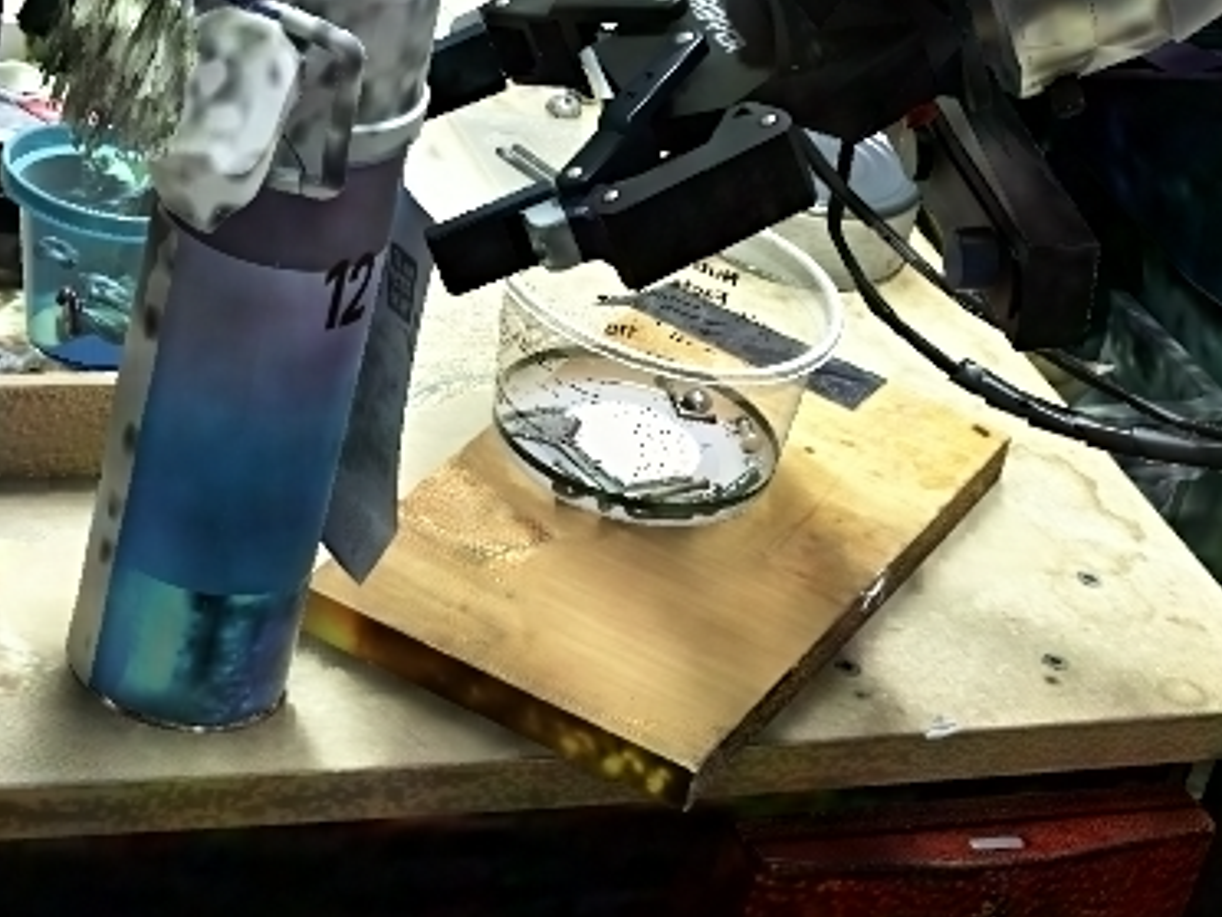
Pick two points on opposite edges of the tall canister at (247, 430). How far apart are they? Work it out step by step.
True span ~ 8.5 cm
Edge pixels: (112, 405), (400, 460)
Apparent span = sqrt((400 - 112)**2 + (460 - 405)**2) = 293 px
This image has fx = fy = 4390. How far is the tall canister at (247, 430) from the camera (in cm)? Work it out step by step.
Depth = focal length * true span / apparent span = 4390 * 8.5 / 293 = 127.4 cm
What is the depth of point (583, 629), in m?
1.363
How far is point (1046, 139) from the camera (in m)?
3.089
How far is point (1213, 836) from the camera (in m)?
1.475
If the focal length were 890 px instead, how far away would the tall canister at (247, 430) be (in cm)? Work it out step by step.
Depth = focal length * true span / apparent span = 890 * 8.5 / 293 = 25.8 cm
